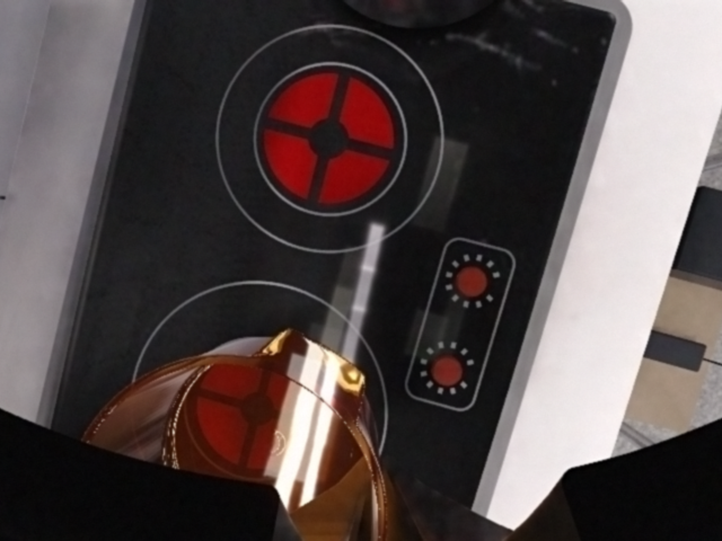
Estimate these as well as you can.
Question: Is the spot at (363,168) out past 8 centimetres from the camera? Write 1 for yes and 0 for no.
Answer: 1

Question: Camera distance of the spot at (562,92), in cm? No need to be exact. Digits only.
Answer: 12

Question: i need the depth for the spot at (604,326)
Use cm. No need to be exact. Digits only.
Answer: 13

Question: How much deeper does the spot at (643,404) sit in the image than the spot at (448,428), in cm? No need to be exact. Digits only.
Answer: 57

